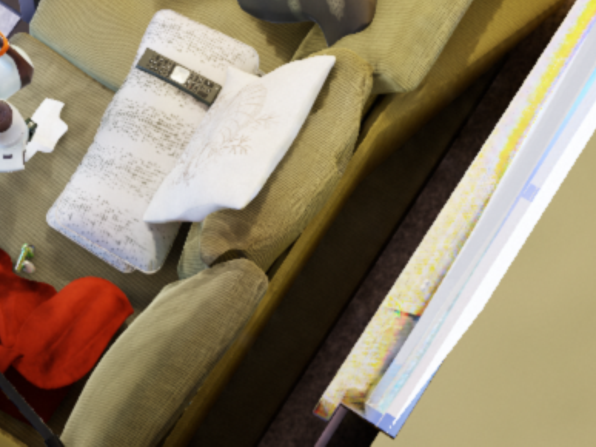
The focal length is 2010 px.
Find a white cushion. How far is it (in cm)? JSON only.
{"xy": [147, 113], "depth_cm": 446.7}
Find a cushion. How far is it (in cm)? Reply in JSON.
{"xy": [105, 413], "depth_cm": 402.2}
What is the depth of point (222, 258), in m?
4.153
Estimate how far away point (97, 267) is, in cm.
453.6
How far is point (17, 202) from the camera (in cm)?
455.7
